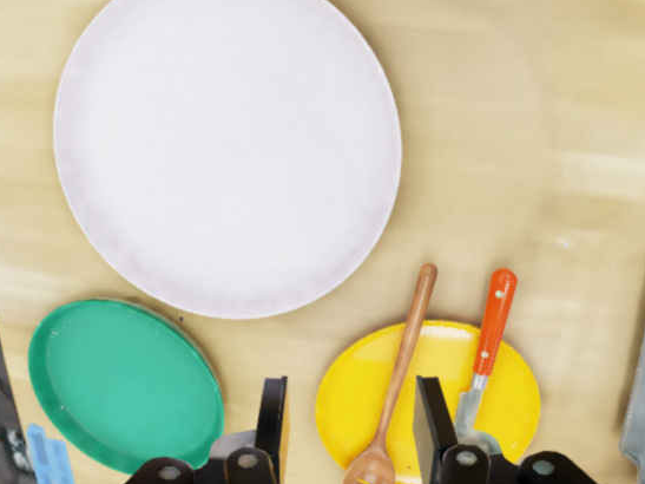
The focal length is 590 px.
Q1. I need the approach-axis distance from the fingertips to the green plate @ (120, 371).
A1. Roughly 26.0 cm.

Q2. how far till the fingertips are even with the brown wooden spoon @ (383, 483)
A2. The brown wooden spoon @ (383, 483) is 22.4 cm ahead.

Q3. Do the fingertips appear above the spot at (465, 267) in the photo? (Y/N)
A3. N.

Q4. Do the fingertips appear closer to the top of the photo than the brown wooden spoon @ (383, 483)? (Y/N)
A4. Y.

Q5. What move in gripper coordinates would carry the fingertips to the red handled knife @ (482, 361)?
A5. The hand-frame displacement from the fingertips to the red handled knife @ (482, 361) is 10.4 cm right, 10.6 cm down and 20.1 cm forward.

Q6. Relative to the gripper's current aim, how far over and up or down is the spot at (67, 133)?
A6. 19.6 cm left and 5.2 cm up to line up with the spot at (67, 133).

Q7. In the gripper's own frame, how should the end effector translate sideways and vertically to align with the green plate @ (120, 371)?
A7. In the gripper's frame, pointing the fingers straight at the green plate @ (120, 371) calls for a shift of 18.3 cm left and 15.3 cm down.

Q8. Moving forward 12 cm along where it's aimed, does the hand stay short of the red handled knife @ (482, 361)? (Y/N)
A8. Y.

